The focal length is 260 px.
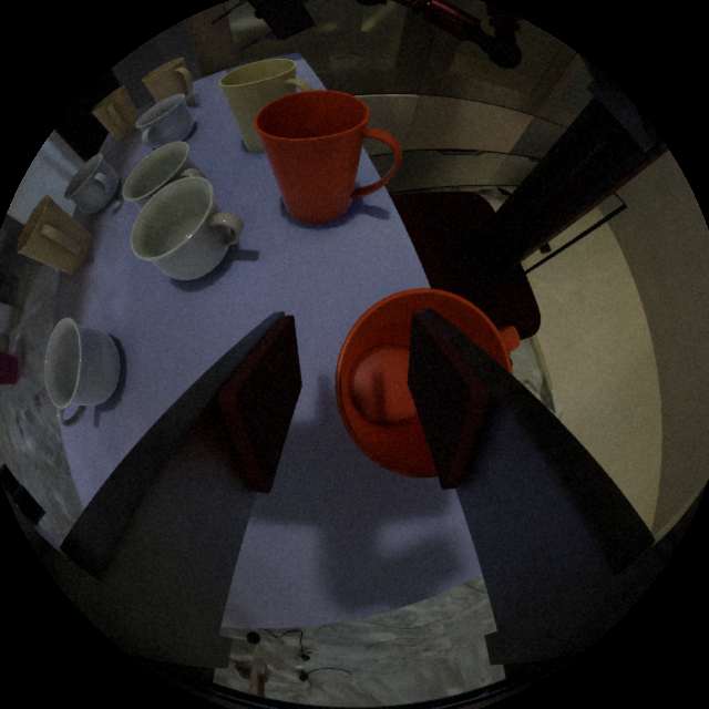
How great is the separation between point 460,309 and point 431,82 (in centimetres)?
89.6

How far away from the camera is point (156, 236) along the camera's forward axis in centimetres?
17.5

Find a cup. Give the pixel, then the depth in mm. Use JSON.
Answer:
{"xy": [175, 222], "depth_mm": 190}

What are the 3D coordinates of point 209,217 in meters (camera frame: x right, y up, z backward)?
(-0.110, 0.104, -0.156)

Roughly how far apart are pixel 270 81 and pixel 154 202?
15.7 centimetres

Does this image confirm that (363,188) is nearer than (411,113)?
Yes

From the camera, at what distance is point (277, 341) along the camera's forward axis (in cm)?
5.5

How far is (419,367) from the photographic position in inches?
2.51

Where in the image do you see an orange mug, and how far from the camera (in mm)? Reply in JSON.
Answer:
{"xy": [293, 129], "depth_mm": 160}

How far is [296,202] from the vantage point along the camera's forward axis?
0.622 feet

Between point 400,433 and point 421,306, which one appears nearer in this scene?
point 421,306

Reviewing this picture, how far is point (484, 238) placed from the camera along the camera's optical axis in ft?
2.071

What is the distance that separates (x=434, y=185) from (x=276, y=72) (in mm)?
1106

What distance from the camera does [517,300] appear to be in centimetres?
67.3

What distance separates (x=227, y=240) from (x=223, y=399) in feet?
0.665

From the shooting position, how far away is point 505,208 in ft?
1.626

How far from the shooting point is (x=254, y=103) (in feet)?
0.509

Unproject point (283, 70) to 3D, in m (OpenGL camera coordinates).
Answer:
(-0.080, 0.319, -0.154)
